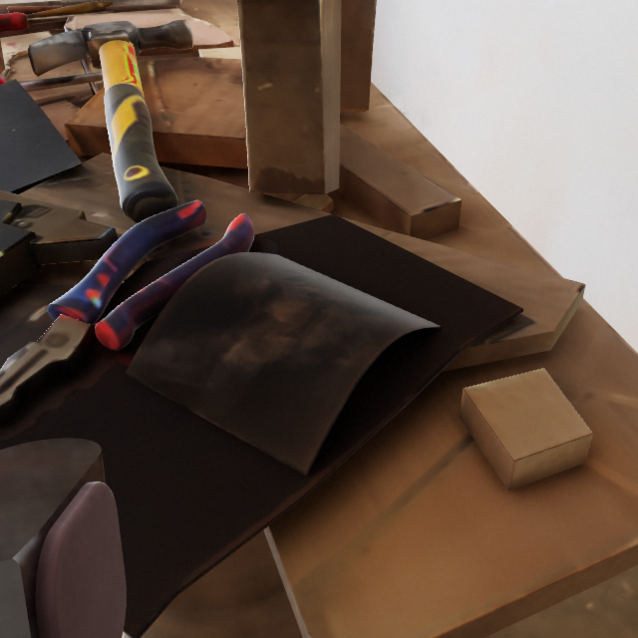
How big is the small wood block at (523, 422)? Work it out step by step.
Actual size ≈ 5.2 cm
Edges: (495, 379), (557, 472)
Size in the image = √((557 − 495)² + (472 − 379)²) = 112 px
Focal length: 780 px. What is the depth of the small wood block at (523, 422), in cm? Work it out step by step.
Distance from the camera = focal length × actual size ÷ size in the image = 780 × 5.2 ÷ 112 = 36.2 cm
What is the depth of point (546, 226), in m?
1.460
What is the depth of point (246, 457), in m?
0.325
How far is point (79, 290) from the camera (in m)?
0.375
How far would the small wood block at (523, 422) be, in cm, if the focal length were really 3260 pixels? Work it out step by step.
Distance from the camera = focal length × actual size ÷ size in the image = 3260 × 5.2 ÷ 112 = 151.4 cm
